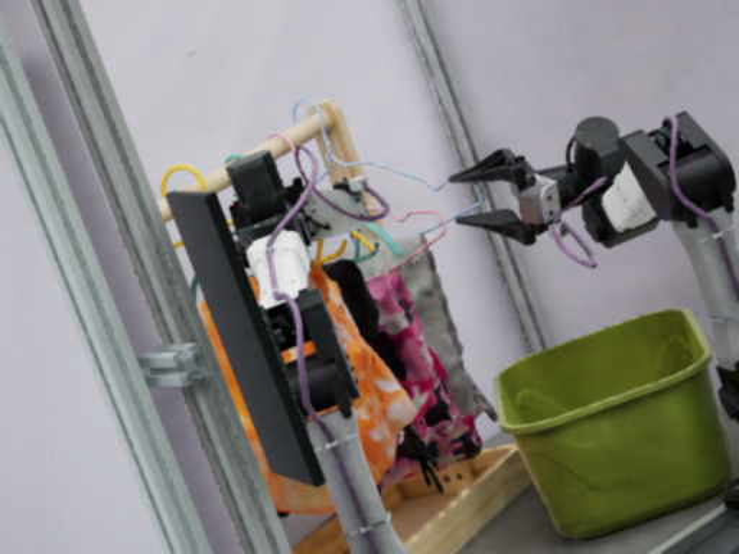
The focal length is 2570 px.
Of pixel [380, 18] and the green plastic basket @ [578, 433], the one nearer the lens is the green plastic basket @ [578, 433].
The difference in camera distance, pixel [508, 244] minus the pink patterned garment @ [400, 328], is 0.52 metres.
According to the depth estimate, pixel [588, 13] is 3.56 metres from the camera.
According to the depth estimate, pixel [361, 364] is 3.16 metres from the camera.
